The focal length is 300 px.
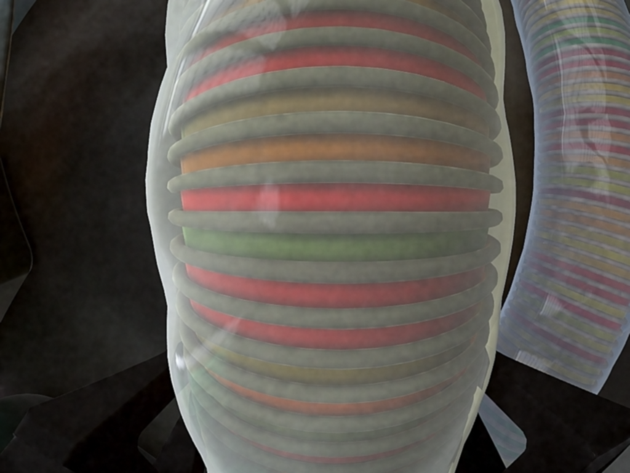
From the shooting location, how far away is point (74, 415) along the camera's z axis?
3.8 cm

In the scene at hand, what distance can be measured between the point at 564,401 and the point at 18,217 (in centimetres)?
38.3

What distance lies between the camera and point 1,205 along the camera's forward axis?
0.572ft

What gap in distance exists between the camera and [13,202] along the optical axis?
7.68 inches

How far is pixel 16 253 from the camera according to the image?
17.6 centimetres

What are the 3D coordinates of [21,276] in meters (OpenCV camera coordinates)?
(-0.272, 0.037, 0.184)

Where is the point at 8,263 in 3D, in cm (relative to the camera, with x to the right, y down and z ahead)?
(-26.3, 2.3, 16.4)

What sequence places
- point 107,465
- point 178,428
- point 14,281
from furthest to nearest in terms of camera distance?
point 14,281 → point 178,428 → point 107,465

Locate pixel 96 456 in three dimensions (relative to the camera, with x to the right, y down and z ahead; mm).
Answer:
(-40, 40, 35)

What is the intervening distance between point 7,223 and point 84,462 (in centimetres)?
28.8

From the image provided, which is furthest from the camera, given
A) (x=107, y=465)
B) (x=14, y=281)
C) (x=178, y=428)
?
(x=14, y=281)

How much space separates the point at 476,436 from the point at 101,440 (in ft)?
0.337

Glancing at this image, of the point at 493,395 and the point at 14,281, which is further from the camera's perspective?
the point at 14,281

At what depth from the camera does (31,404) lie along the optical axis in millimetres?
171

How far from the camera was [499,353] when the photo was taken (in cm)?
7.0

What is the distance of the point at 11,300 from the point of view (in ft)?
0.652

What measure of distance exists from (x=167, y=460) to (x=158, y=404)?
0.034 meters

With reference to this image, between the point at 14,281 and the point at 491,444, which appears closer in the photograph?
the point at 491,444

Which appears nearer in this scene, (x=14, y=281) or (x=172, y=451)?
(x=172, y=451)

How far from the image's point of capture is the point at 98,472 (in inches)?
1.32

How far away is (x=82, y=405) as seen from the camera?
0.138ft

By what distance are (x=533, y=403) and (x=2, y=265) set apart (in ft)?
1.073
